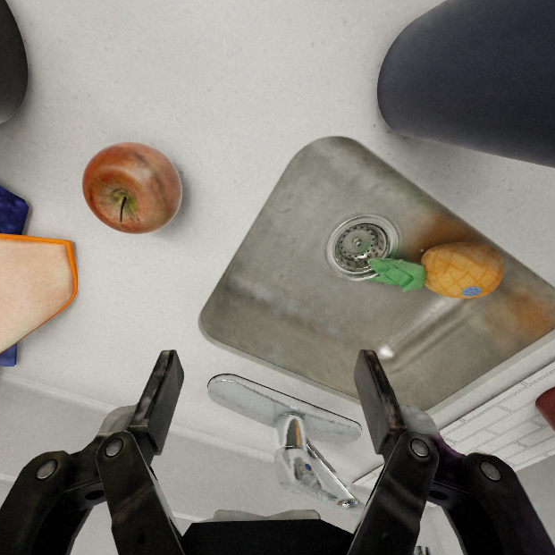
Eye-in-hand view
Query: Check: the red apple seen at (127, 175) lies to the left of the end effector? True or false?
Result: True.
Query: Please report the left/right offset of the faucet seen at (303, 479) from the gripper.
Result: Right: 3.8 cm.
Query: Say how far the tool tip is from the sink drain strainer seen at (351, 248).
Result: 35.8 cm.
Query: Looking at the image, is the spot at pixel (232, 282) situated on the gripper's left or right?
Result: Left.
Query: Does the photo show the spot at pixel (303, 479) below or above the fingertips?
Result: Below.
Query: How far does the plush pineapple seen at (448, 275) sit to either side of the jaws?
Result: Right: 24.7 cm.
